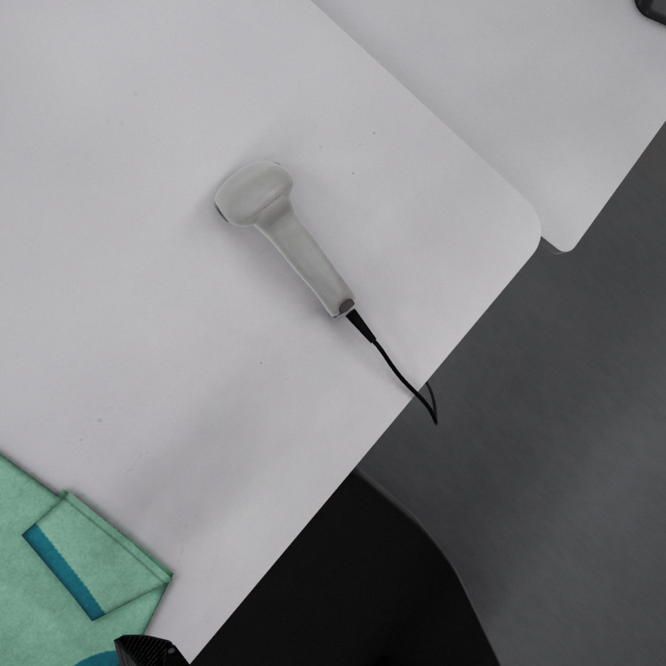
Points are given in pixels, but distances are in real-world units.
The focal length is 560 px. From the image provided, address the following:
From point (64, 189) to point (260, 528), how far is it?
36.3 cm

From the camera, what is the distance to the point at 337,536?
1017 mm

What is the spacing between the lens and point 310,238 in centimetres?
47.9

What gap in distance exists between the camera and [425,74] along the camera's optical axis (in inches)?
23.59

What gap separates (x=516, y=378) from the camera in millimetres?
1347

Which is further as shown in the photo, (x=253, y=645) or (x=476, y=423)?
(x=476, y=423)

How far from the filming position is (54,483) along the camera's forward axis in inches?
20.22

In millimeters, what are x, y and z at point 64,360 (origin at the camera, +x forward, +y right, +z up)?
(515, -245, -25)

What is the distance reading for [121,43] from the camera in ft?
1.71

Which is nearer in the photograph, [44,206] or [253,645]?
[44,206]

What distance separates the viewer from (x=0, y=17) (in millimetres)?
510

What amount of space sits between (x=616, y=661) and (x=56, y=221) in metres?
1.56

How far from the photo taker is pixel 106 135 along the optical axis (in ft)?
1.70

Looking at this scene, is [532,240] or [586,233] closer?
[532,240]

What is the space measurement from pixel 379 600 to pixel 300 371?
673 mm

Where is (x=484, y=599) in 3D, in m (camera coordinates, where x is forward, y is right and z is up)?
(1.334, 0.360, -0.632)

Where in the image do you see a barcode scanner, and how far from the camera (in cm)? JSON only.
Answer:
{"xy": [274, 210], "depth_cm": 45.7}

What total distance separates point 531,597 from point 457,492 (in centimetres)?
31.5
